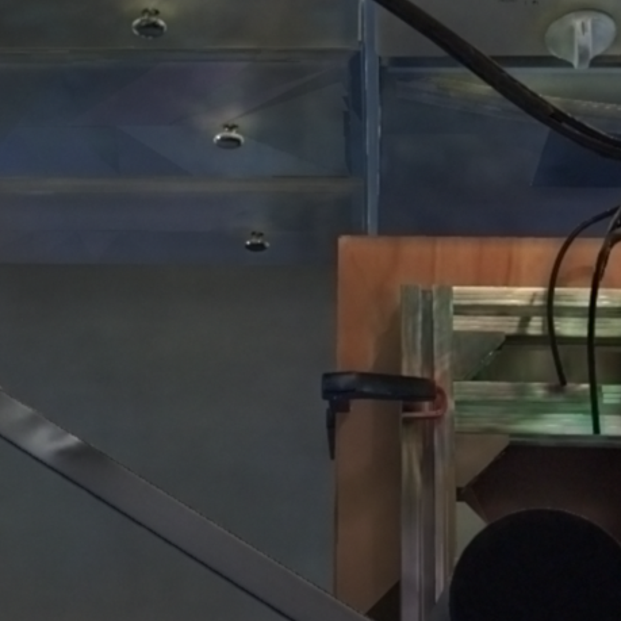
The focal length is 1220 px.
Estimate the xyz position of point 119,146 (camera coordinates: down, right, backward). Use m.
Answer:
(-0.184, -0.215, -1.367)

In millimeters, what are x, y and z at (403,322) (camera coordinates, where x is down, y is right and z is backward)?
(9, 68, -898)

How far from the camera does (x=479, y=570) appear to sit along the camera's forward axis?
0.221m

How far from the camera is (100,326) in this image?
1834mm

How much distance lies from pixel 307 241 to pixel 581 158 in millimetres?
494

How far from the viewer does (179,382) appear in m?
1.803

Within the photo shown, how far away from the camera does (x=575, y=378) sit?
3.018 ft

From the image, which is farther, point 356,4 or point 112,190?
point 112,190

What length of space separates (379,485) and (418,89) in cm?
37.6

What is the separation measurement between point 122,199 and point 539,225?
50.7 cm

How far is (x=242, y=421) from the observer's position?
5.844 ft

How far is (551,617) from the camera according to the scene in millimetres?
218

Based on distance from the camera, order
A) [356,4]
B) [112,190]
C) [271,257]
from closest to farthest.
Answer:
[356,4] < [112,190] < [271,257]

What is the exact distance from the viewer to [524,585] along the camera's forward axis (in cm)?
22.0

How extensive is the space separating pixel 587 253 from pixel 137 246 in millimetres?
849

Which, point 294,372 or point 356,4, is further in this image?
point 294,372

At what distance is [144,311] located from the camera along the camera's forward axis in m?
1.838

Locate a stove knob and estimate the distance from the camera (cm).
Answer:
(574, 27), 98.1 cm
